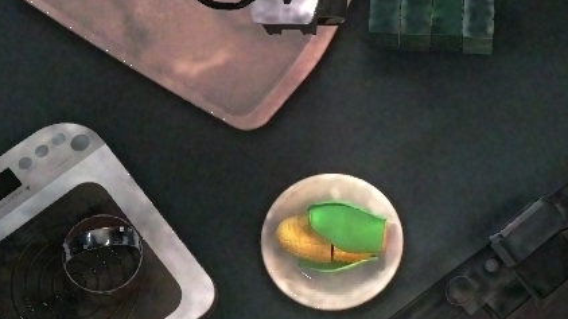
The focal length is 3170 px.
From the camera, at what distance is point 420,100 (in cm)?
225.6

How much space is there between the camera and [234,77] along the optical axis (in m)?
2.264

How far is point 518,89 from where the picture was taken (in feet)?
7.399

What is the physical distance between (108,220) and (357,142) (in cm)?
19.4

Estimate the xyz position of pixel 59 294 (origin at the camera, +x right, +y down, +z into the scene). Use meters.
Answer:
(-0.155, 0.093, 2.190)

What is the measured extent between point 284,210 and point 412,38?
0.152 metres

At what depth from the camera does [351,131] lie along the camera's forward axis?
2251 mm

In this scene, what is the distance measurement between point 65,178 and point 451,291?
0.281m

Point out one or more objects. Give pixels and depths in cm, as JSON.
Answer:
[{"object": "green sushi slice", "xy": [420, 34], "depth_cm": 223.3}, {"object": "toy vegetable", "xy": [321, 244], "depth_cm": 218.7}, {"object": "dark green block", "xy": [479, 18], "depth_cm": 223.4}]

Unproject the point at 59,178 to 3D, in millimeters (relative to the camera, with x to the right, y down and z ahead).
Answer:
(-156, 13, 2215)

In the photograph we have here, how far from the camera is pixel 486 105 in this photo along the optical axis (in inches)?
88.68

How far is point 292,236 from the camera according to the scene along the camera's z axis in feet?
7.188

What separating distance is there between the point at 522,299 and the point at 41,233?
339mm

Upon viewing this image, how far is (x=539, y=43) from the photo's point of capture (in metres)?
2.265

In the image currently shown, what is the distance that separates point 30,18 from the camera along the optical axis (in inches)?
90.06
